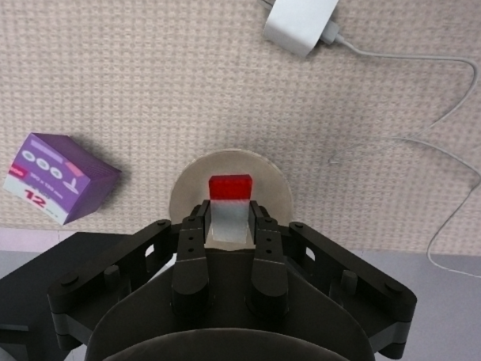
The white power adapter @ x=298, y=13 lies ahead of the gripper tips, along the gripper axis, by 2.4 centimetres.
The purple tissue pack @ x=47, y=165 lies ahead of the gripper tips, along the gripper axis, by 1.2 centimetres.
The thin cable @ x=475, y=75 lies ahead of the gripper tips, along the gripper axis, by 2.7 centimetres.
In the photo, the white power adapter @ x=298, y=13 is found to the right of the gripper.
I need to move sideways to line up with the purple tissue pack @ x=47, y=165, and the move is 17.4 centimetres left.
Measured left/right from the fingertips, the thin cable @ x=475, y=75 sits 22.6 centimetres right.
